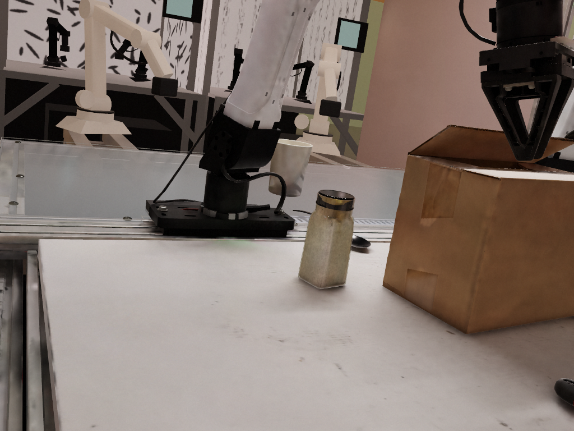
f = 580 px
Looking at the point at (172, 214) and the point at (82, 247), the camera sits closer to the point at (82, 247).
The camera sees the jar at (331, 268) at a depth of 650 millimetres.
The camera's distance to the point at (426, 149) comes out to 647 millimetres.
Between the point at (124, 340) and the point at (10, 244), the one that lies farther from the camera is the point at (10, 244).
